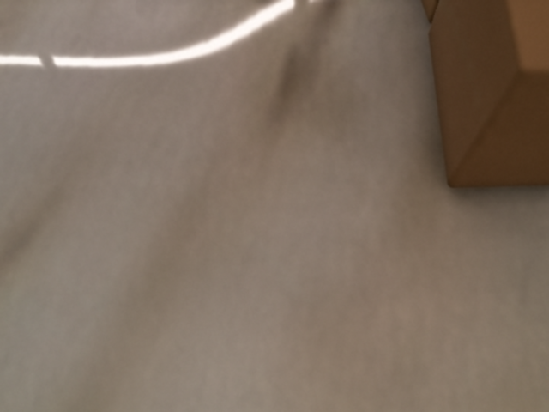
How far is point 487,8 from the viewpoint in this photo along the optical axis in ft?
0.409

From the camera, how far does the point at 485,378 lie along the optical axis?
0.134 meters

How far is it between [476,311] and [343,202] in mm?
46

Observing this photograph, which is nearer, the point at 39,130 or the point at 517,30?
the point at 517,30

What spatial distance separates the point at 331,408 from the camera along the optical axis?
13.1 cm

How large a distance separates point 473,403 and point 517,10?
9.1cm

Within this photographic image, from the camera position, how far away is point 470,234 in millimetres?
150

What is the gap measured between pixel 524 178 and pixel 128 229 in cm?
11.1

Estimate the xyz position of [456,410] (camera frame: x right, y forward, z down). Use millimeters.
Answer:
(44, 131, 50)

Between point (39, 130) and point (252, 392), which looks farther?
point (39, 130)

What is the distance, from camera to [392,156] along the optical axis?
0.526 feet

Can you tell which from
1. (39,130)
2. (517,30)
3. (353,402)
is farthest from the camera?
(39,130)

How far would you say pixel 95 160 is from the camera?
160 millimetres

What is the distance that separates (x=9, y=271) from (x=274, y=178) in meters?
0.078

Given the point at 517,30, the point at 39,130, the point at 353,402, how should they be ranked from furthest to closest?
1. the point at 39,130
2. the point at 353,402
3. the point at 517,30

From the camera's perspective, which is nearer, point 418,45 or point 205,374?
point 205,374

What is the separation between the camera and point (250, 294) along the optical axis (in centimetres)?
14.3

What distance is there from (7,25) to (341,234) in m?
0.134

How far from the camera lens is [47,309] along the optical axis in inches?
5.61

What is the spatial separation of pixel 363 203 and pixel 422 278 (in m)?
0.026

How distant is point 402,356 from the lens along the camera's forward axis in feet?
0.446

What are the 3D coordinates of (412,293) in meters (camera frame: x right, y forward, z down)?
(0.037, 0.143, 0.023)

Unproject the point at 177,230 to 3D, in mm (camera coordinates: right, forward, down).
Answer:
(-27, 150, 7)
